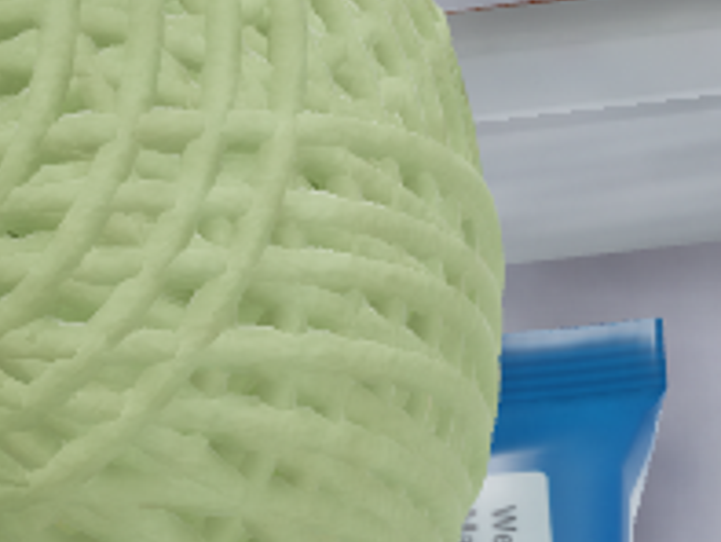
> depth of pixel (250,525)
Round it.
32 cm
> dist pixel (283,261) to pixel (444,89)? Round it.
3 cm
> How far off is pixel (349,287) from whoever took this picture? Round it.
32 cm
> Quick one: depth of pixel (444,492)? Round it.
33 cm
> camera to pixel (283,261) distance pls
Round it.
32 cm
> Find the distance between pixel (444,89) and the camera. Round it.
34 cm
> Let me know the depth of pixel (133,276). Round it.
31 cm
